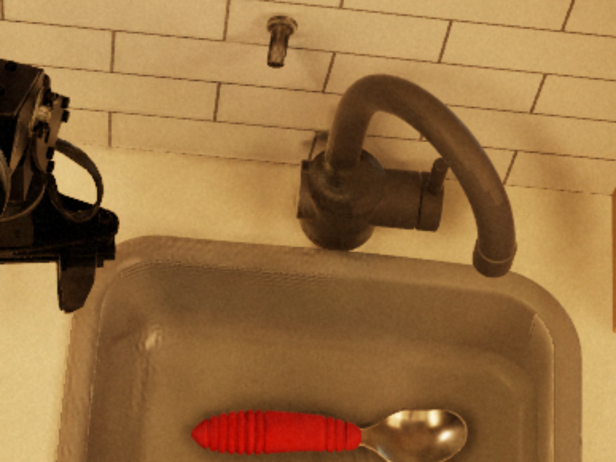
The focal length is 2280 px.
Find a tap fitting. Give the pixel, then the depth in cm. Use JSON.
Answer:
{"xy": [433, 198], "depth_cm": 108.9}

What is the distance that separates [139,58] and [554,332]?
9.50 inches

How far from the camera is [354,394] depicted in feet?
3.787

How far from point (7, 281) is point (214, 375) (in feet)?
0.405

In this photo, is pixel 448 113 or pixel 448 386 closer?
pixel 448 113

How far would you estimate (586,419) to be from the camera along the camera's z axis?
3.573 feet

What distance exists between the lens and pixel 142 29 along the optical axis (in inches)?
40.48

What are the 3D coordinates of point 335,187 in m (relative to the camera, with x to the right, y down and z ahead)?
(0.013, -0.021, 1.082)

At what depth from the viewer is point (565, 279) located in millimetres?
1121

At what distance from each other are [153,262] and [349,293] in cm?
9.8

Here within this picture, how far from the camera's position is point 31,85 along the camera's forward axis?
0.856 m

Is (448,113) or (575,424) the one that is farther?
(575,424)

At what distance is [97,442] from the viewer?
3.701ft

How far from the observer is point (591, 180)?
1.132 m

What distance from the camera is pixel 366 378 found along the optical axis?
115.9cm

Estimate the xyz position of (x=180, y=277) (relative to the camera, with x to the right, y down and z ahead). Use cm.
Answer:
(-6.2, 2.3, 111.5)

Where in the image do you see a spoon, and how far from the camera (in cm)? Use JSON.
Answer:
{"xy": [272, 432], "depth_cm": 112.2}

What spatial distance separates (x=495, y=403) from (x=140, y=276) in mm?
195

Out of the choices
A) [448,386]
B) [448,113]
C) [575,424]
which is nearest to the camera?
[448,113]
